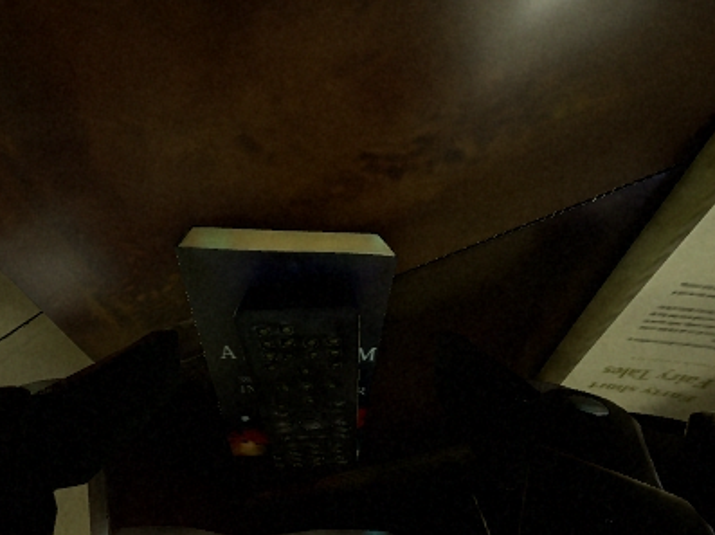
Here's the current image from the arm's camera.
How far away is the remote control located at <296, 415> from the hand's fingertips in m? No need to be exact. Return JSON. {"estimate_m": 0.08}
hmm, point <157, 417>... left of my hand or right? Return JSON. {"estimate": "left"}
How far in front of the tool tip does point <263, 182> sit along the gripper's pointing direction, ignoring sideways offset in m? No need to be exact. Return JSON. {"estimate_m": 0.06}
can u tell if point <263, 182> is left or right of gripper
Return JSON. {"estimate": "left"}
